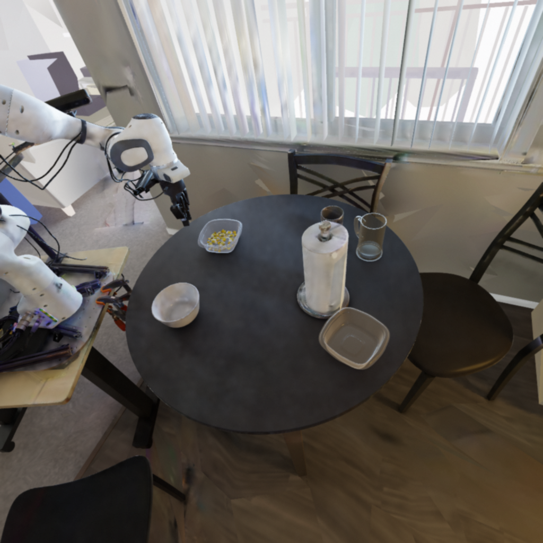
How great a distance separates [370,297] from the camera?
3.487ft

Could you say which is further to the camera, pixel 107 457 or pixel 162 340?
pixel 107 457

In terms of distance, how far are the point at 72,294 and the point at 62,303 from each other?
51mm

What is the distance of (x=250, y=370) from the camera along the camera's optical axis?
3.100ft

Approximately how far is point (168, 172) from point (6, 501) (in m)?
1.725

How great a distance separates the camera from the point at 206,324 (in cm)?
107.6

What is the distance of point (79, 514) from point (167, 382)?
51.2cm

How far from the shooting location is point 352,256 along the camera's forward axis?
119.6 centimetres

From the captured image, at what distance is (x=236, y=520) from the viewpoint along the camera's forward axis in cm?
131.5

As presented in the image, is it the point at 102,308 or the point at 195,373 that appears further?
the point at 102,308

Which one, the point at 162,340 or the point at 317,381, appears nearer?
the point at 317,381

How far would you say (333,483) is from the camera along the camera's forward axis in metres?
1.355

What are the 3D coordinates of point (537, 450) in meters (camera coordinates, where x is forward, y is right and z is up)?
(1.341, 1.124, -0.755)

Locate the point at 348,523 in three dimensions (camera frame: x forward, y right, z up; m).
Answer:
(1.264, 0.305, -1.000)

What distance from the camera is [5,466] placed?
1.575 metres

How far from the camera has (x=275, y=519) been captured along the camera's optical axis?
4.268ft

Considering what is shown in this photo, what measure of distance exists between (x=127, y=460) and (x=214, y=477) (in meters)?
0.509
